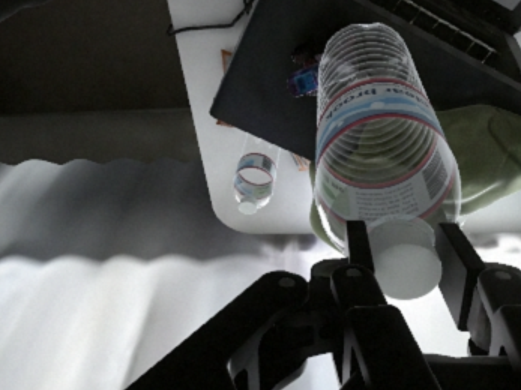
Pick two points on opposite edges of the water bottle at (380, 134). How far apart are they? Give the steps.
Real size ≈ 5.6 cm
Edges: (316, 140), (441, 130)
Size in pixels = √((441 - 316)² + (140 - 130)²) = 125 px
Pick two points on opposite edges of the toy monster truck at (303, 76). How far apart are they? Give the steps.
Real size ≈ 5.9 cm
Edges: (301, 95), (307, 42)
Size in pixels = √((307 - 301)² + (95 - 42)²) = 53 px
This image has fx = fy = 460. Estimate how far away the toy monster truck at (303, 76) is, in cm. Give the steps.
Depth = focal length × real size / size in pixels = 460 × 5.9 / 53 = 51.2 cm
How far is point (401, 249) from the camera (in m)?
0.15
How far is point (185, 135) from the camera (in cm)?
150.0
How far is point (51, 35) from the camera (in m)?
1.49
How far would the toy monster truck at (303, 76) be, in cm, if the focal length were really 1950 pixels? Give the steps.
Depth = focal length × real size / size in pixels = 1950 × 5.9 / 53 = 217.1 cm
